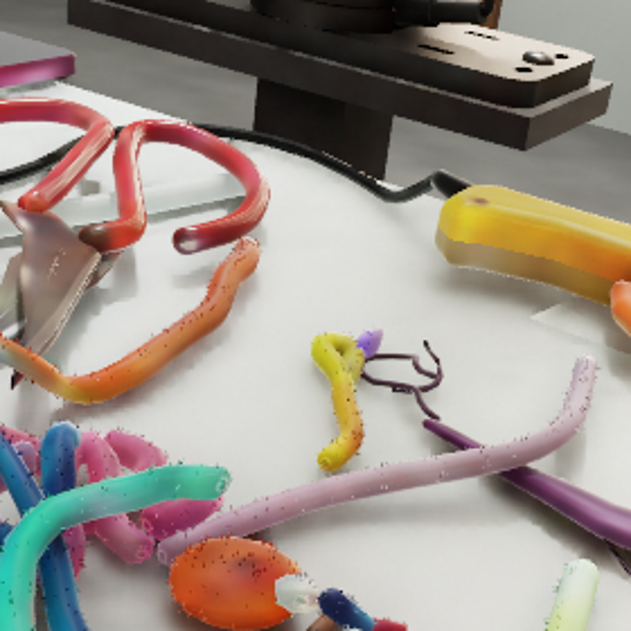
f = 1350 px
Of the two, the red handled scissors at x=46, y=282 and the surface at x=158, y=456, the farther is the red handled scissors at x=46, y=282.
Of the surface at x=190, y=474 and the surface at x=102, y=134, the one in front from the camera's view is the surface at x=190, y=474.
The camera sees the surface at x=341, y=111 at a depth of 21 in.
Of the surface at x=73, y=235 and the surface at x=312, y=140, the lower depth value goes to the surface at x=73, y=235.
In this image, the depth of the surface at x=19, y=118 is roughly 16 in.
